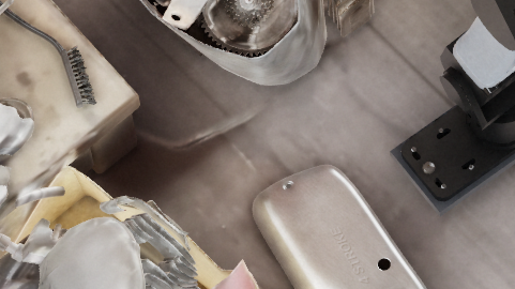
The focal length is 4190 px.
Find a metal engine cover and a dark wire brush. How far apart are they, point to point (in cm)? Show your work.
Metal engine cover: at (339, 247), depth ≈ 401.5 cm
Dark wire brush: at (78, 101), depth ≈ 398.2 cm
Gap in the image plane ≈ 28.6 cm
Depth gap = 401.5 - 398.2 = 3.3 cm
Straight-line distance = sqrt(gap in the image plane^2 + depth gap^2) = sqrt(28.6^2 + 3.3^2) = 28.8 cm
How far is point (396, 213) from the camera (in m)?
4.07
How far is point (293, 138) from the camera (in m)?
4.11
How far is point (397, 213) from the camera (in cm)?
407.0
